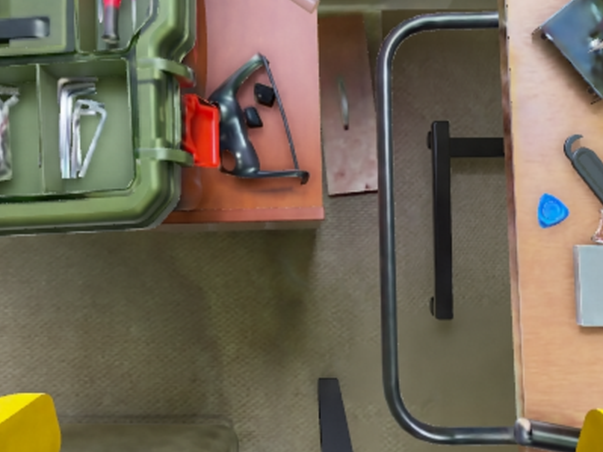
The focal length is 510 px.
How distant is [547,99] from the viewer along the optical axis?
39.4cm

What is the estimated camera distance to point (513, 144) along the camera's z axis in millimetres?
394

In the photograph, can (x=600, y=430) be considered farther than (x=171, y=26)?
No

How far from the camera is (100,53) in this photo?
346 millimetres

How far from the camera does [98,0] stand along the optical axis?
365 mm

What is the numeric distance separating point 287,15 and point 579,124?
31.1 cm

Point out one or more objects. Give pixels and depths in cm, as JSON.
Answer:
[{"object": "soldering iron stand", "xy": [600, 21], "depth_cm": 37.7}]

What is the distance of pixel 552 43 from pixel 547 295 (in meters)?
0.198

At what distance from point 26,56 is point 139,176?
0.383 feet

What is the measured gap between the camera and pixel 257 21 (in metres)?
0.538

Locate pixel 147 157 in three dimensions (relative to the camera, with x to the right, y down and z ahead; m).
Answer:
(-0.104, -0.046, 0.341)

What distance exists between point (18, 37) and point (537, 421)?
1.511 feet

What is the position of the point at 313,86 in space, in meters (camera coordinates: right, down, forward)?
(0.013, -0.149, 0.535)

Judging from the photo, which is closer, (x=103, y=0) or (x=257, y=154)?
(x=103, y=0)

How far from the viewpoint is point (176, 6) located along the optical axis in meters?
0.345

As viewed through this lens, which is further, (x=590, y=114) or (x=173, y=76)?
(x=590, y=114)

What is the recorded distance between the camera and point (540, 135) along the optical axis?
394mm

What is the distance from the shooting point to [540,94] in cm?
39.4
